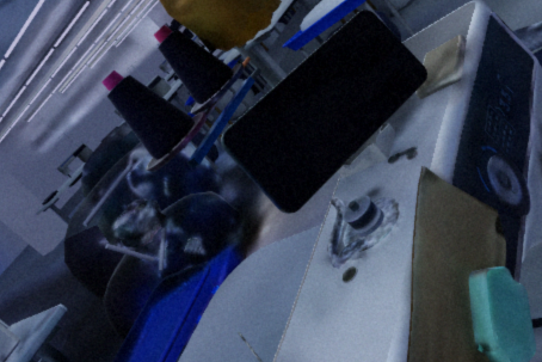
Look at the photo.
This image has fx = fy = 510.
### 5 in: is the dark rectangular slab @ (289, 171) wider than that? Return a boolean.
false

### As seen in the photo, which lies farther from the camera: the mint green block @ (497, 341) or the dark rectangular slab @ (289, 171)? Tell me briefly.
The dark rectangular slab is farther.

### Estimate how far the mint green block @ (497, 341) lies from the dark rectangular slab @ (289, 171) in the physical scene. Use inches. Tell me briefly.
Roughly 6.2 in.

